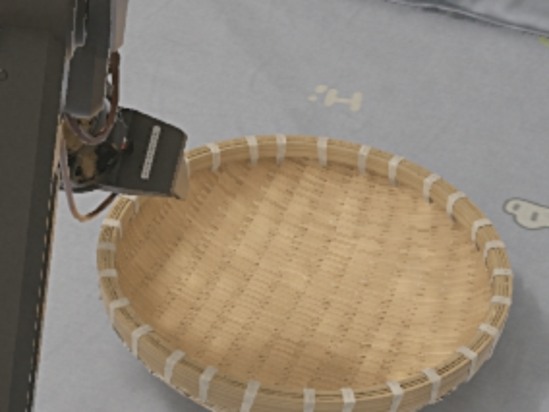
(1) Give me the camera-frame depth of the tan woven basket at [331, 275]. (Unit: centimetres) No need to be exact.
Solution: 105 cm
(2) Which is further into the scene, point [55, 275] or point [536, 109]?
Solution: point [536, 109]
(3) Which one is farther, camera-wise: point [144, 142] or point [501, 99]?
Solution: point [501, 99]
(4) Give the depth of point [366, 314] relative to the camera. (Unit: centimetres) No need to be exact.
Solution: 101 cm
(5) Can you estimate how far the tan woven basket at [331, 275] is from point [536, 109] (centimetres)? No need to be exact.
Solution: 29 cm
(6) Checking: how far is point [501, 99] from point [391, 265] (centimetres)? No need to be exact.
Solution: 26 cm
